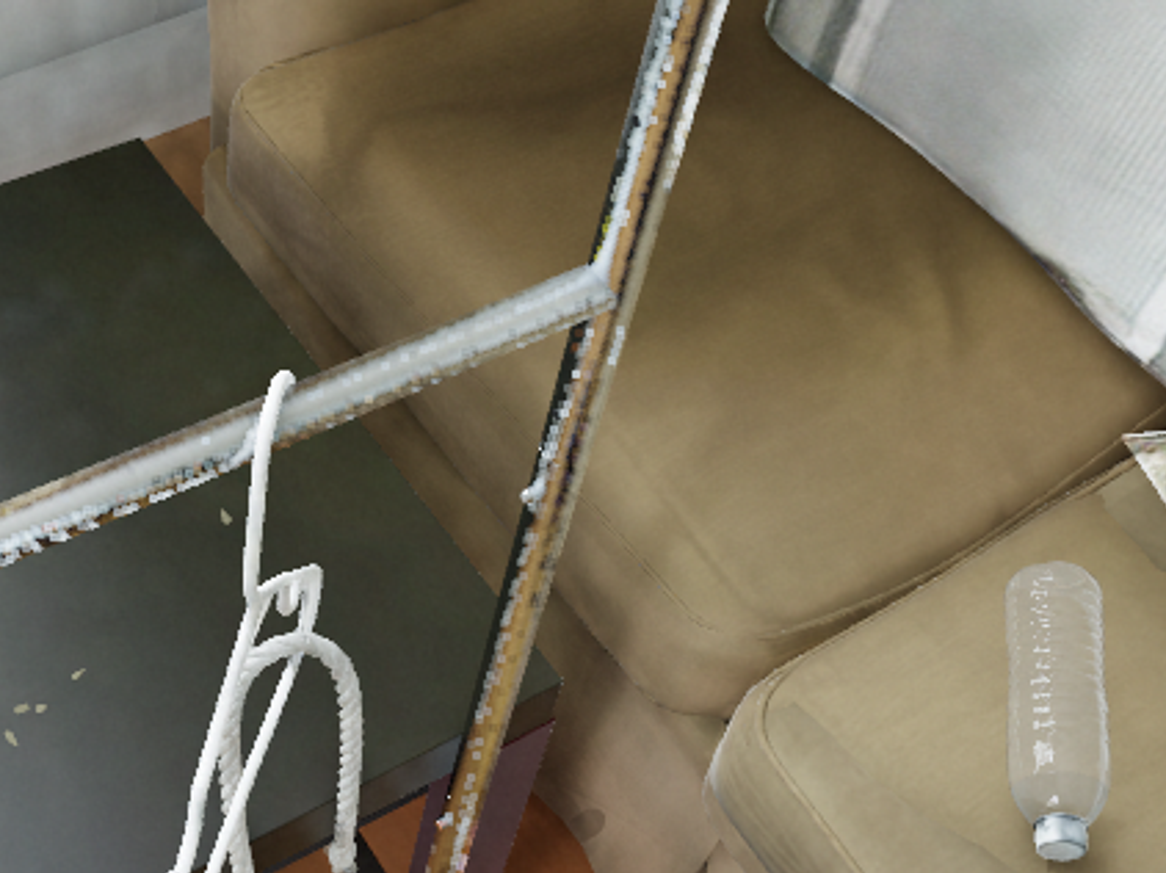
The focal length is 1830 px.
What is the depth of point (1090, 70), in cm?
135.8
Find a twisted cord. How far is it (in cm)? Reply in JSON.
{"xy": [233, 774], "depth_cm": 100.7}
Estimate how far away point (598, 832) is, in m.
1.529
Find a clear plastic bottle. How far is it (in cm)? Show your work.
Location: (1040, 653)
Edge pixels: (1008, 694), (1107, 692)
Span in pixels = √((1107 − 1008)² + (694 − 692)²) = 99 px
Real span ≈ 5.9 cm
Depth = focal length × real span / span in pixels = 1830 × 5.9 / 99 = 109.1 cm
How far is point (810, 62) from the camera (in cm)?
152.8
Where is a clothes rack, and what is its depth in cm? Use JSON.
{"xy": [670, 111], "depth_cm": 69.9}
